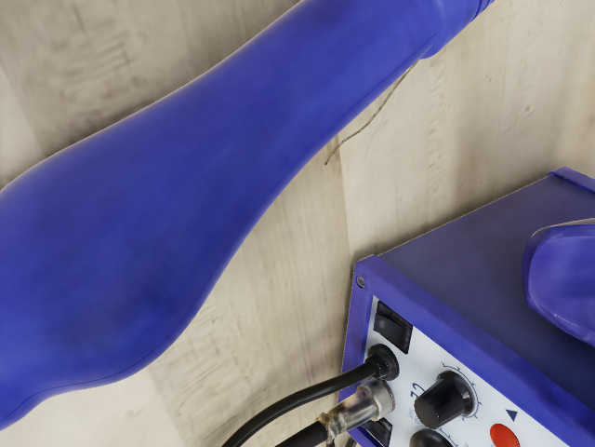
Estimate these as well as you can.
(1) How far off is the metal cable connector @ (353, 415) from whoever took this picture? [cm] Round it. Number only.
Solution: 26
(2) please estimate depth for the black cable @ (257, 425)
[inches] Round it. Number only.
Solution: 10
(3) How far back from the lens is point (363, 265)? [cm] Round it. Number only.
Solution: 26
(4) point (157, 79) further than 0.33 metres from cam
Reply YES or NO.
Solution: NO
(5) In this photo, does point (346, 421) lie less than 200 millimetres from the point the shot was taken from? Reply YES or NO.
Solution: NO
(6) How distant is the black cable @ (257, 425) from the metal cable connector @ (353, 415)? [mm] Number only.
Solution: 40
